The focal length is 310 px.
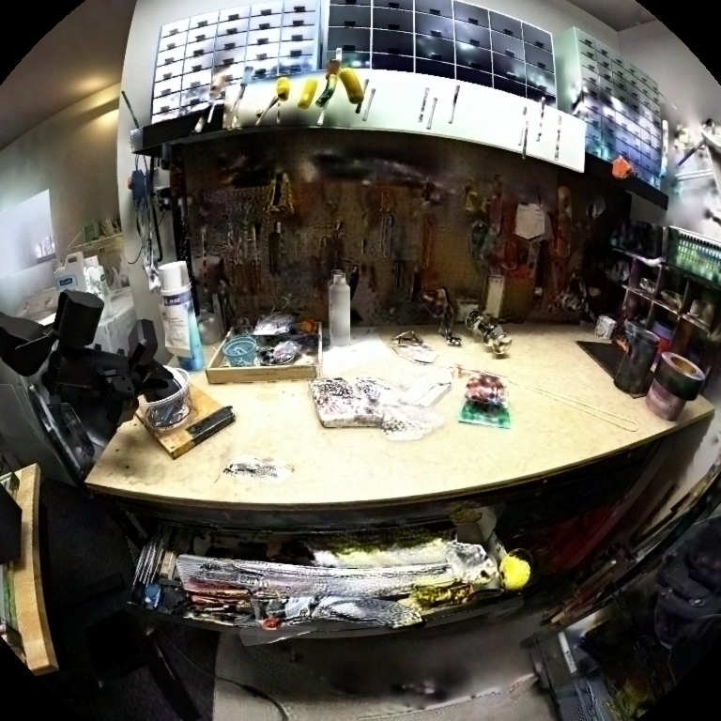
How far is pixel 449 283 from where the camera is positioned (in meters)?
0.885

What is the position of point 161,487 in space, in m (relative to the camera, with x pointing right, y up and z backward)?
(-0.297, -0.190, -0.374)

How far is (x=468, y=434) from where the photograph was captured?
50.4 cm

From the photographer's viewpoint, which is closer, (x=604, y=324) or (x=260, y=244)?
(x=260, y=244)

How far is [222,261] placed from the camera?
2.574ft

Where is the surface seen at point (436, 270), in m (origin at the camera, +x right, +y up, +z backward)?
(0.219, 0.260, -0.862)

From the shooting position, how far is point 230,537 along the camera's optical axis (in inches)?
20.53

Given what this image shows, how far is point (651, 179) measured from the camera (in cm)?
54.7

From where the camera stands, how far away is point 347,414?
1.686ft

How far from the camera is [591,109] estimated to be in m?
0.461

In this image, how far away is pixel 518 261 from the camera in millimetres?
866

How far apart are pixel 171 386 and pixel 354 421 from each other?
342 millimetres

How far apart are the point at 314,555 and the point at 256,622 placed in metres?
0.150

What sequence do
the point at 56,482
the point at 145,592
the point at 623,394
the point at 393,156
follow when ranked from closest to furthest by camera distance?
the point at 145,592 → the point at 623,394 → the point at 393,156 → the point at 56,482

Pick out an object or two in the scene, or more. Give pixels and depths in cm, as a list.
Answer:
- tall white capped spray can (181, 327): 60.4 cm
- speckled rectangular package (345, 411): 52.0 cm
- wooden board (216, 414): 50.9 cm

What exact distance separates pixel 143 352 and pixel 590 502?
35.74 inches

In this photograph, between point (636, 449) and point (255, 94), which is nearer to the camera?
point (255, 94)

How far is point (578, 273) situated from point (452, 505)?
92.7 cm
